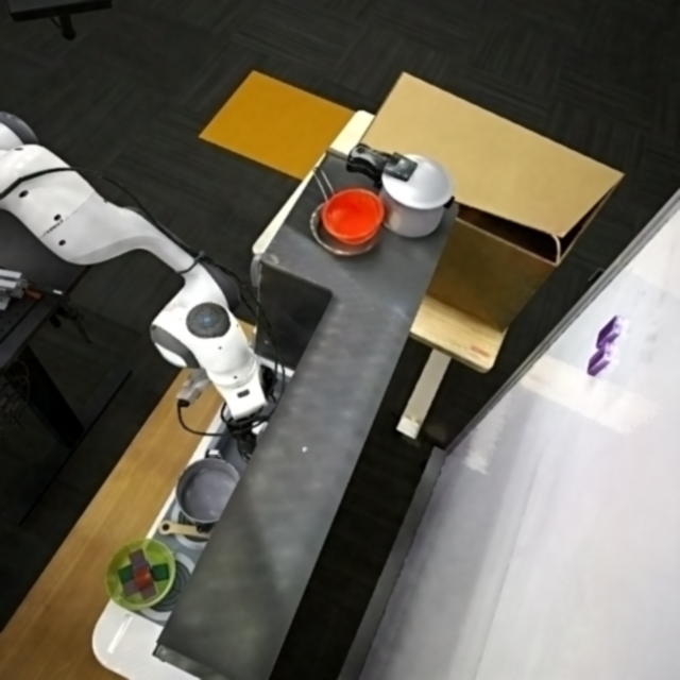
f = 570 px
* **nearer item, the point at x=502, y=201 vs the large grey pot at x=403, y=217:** the large grey pot at x=403, y=217
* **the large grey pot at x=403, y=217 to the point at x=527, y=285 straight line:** 2 feet
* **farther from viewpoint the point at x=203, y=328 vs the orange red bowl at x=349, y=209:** the orange red bowl at x=349, y=209
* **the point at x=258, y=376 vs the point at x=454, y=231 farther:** the point at x=454, y=231
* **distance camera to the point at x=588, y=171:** 5 feet
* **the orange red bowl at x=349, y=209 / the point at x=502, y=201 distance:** 2 feet
